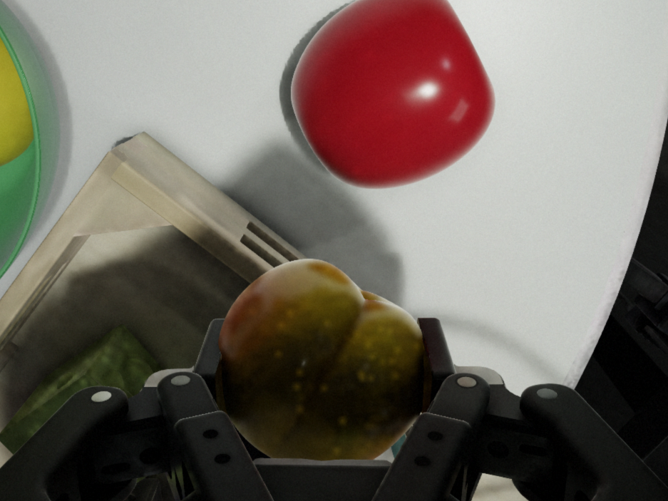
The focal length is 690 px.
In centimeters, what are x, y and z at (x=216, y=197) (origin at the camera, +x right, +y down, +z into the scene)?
(-5.3, -2.4, 31.1)

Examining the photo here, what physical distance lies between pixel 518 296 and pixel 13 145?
237 millimetres

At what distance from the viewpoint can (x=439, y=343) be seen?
0.643ft

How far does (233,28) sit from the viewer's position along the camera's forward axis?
30.3 centimetres

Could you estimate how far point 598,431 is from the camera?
152 mm

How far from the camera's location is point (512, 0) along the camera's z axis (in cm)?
29.8

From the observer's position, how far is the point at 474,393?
0.167 meters

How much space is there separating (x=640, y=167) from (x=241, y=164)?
0.184m

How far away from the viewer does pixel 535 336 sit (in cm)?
34.7

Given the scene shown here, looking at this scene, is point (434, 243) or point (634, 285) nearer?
point (434, 243)

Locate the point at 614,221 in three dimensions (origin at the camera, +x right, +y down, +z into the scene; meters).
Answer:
(0.132, -0.013, 0.328)

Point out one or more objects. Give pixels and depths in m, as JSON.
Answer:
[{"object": "red fruit", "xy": [415, 72], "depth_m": 0.238}, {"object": "yellow fruit", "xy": [349, 378], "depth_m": 0.177}]

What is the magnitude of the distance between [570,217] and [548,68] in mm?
70

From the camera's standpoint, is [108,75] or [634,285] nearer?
[108,75]

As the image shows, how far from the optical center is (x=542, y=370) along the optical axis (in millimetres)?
353

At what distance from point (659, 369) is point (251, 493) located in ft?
2.802

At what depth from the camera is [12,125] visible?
273 mm

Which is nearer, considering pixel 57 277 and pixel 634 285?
pixel 57 277
